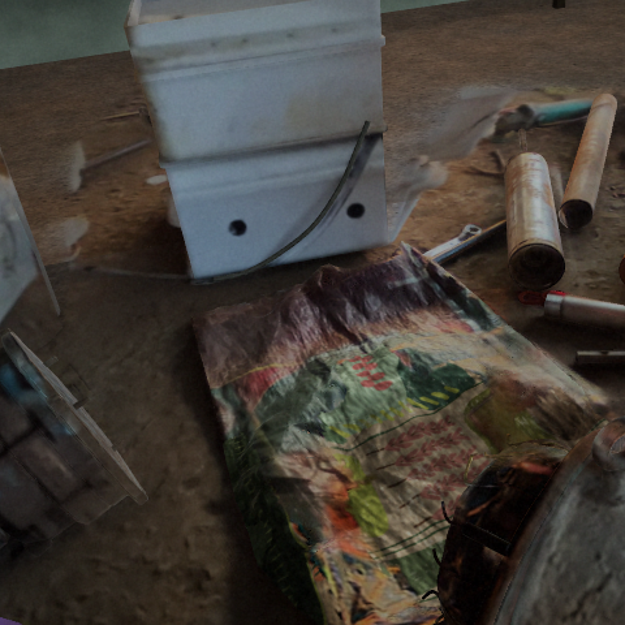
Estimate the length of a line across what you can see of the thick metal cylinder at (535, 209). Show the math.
Physical size ≈ 8.9 cm
Endpoints: (506, 211), (554, 209)
Apparent size = √((554 − 506)² + (211 − 209)²) = 48 px
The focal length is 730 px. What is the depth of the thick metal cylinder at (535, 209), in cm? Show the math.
Depth = focal length × physical size / apparent size = 730 × 8.9 / 48 = 135.4 cm
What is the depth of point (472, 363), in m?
1.080
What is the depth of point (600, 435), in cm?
49.3
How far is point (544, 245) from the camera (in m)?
1.225
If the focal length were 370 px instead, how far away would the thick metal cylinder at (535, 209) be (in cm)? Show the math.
Depth = focal length × physical size / apparent size = 370 × 8.9 / 48 = 68.6 cm
